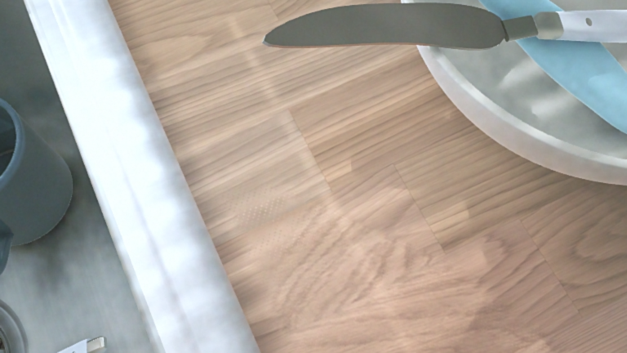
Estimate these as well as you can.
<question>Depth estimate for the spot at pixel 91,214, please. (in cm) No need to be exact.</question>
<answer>approximately 52cm</answer>
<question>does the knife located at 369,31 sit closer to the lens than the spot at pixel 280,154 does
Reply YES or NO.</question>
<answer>YES</answer>
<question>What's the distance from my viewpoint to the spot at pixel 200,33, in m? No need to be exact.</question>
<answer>approximately 0.35m</answer>
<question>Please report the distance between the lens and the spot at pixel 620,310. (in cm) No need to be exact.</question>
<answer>approximately 29cm</answer>
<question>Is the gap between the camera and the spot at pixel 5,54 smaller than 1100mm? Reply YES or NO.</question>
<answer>YES</answer>
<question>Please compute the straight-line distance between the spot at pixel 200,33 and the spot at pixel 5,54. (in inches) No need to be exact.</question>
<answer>approximately 9in</answer>
